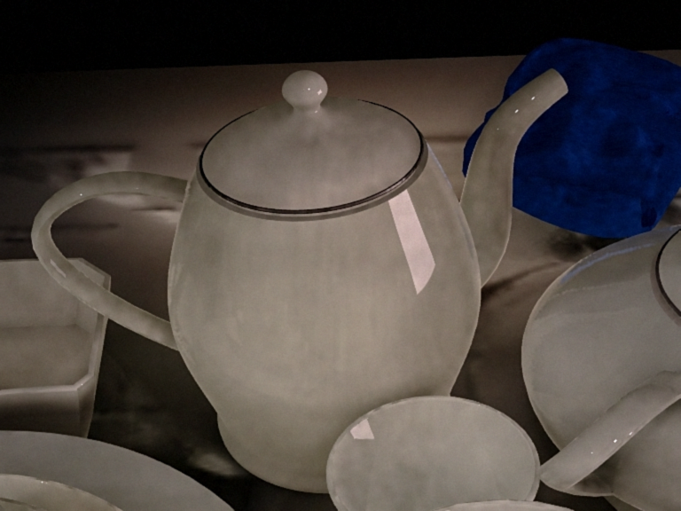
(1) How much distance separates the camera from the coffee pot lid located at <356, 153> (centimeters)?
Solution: Somewhere near 46.8 centimetres.
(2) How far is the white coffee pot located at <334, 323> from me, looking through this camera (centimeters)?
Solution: Somewhere near 46.6 centimetres.
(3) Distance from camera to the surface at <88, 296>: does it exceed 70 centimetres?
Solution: no
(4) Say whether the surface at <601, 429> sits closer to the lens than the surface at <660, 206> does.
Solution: yes
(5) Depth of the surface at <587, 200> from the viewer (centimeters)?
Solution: Around 63.8 centimetres.
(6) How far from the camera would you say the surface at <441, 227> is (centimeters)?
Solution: It's roughly 48.0 centimetres from the lens.
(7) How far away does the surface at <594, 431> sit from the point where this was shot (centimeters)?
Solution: Roughly 41.2 centimetres.
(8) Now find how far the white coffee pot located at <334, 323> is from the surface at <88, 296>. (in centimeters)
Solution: It comes to 11.7 centimetres.
